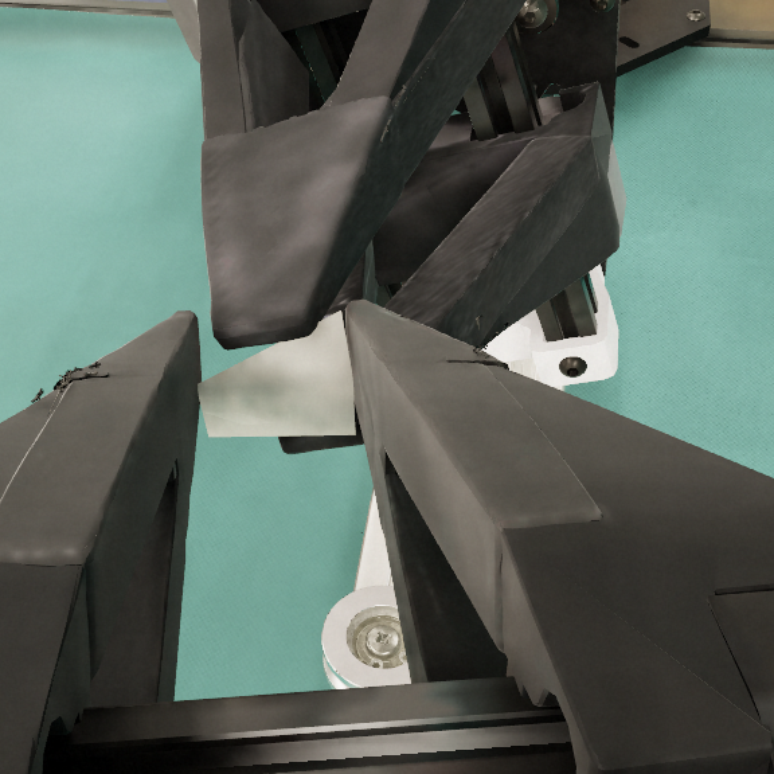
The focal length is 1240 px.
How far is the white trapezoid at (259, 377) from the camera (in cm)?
15.5
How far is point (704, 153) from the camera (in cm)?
56.8
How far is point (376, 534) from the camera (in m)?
0.394
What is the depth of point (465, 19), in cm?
17.1
